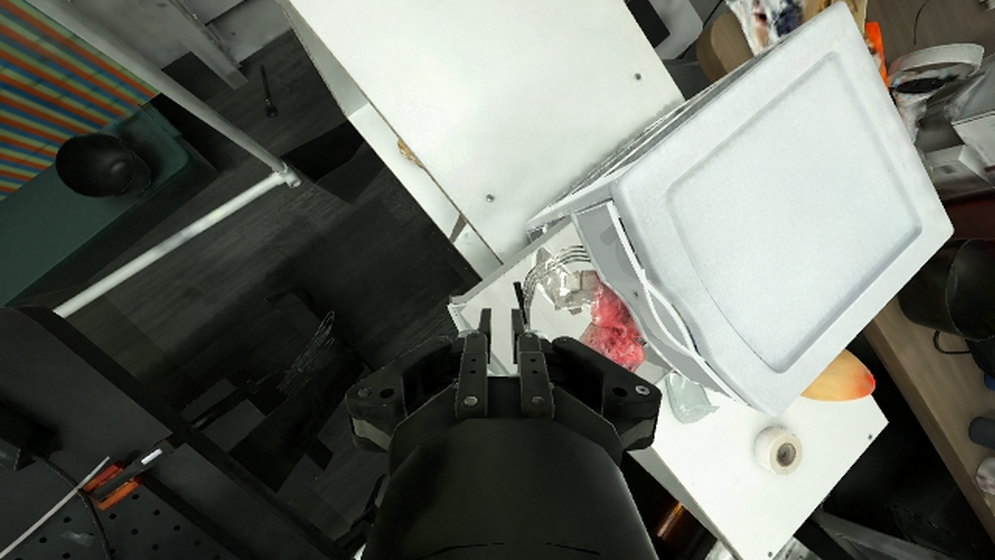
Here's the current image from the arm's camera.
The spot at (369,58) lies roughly 286 millimetres from the fingertips.
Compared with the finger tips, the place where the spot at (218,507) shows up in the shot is lower.
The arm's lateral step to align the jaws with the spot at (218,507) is 306 millimetres left.
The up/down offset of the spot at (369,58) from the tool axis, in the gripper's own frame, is 204 millimetres up.
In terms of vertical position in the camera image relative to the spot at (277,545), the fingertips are further up.
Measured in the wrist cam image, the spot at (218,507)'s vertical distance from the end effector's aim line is 244 millimetres down.
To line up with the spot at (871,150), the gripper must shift right.
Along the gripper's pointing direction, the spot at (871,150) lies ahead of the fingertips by 21 millimetres.
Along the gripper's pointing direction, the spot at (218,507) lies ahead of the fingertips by 42 millimetres.
